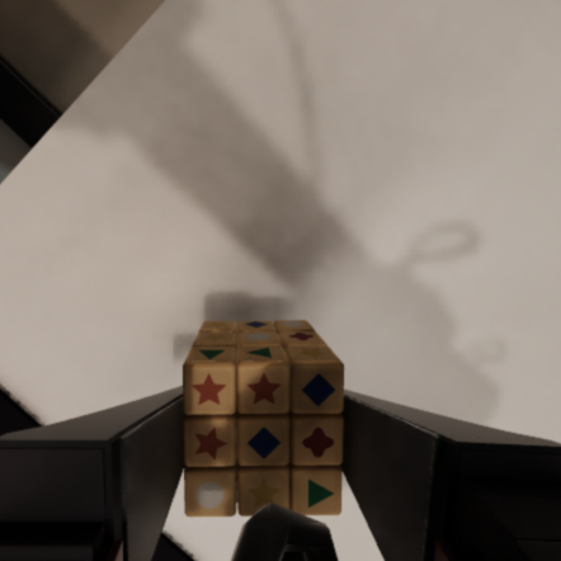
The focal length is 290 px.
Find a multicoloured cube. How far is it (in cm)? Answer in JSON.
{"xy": [244, 435], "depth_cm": 10.4}
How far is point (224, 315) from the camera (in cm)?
19.7
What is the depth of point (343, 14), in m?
0.18
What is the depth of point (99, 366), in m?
0.20
